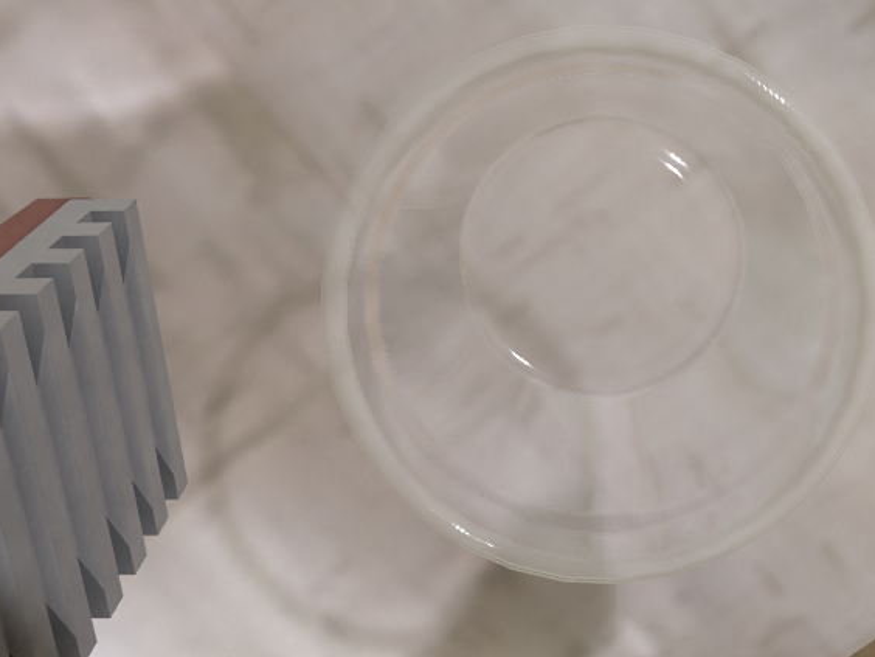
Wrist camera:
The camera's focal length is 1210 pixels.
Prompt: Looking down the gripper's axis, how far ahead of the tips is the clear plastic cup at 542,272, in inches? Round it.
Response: ~2 inches

